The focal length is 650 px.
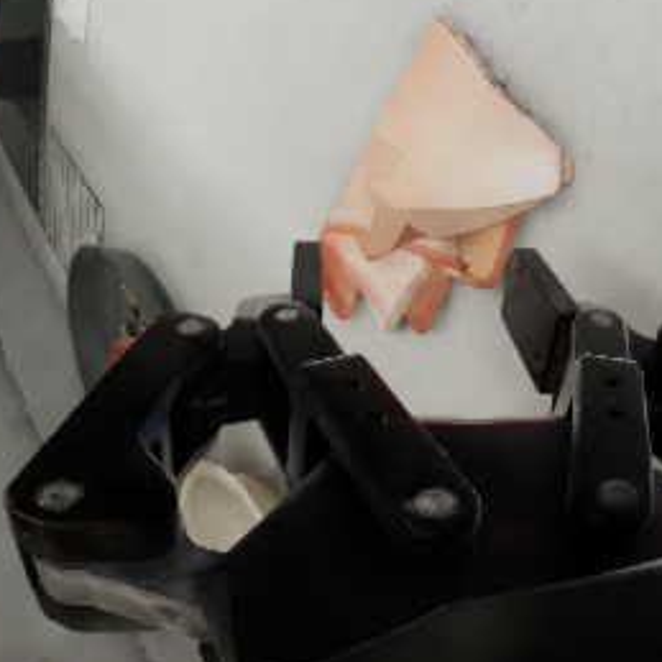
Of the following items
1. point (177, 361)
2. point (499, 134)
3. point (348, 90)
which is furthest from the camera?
point (348, 90)

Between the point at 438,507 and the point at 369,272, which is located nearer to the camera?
the point at 438,507

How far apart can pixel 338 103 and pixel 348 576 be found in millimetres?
262

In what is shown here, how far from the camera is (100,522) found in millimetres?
78

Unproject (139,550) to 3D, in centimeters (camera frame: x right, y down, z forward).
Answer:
(-2.4, 3.0, 8.2)

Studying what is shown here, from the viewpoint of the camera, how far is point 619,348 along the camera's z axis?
4.77 inches

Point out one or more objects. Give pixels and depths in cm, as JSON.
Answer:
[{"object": "peach napkin", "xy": [443, 195], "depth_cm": 25.2}]

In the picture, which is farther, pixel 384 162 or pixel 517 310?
pixel 384 162

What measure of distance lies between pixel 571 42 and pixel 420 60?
0.221ft

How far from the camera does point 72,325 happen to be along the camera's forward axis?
2.134ft

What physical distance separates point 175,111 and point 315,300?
13.37 inches

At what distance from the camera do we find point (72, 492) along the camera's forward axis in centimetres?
8.2

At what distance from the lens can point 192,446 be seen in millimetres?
126

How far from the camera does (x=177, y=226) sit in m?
0.469

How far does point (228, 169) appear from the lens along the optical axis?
393 mm

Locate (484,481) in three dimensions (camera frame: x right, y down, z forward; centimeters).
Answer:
(2.3, 2.3, 9.5)

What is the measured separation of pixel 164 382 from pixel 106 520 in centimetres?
3.2

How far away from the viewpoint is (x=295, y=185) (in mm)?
346
